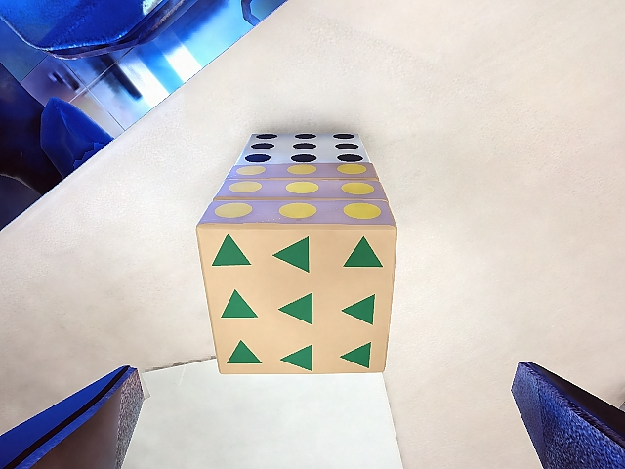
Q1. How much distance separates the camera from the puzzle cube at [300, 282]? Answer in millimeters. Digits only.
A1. 120

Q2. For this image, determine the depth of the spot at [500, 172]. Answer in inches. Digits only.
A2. 8.8

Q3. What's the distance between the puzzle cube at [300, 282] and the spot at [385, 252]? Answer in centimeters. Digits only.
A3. 2.7

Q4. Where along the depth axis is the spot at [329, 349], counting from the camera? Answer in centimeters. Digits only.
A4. 13.2

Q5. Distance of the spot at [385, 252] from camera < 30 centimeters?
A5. Yes

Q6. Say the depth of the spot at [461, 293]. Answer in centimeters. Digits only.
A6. 26.2

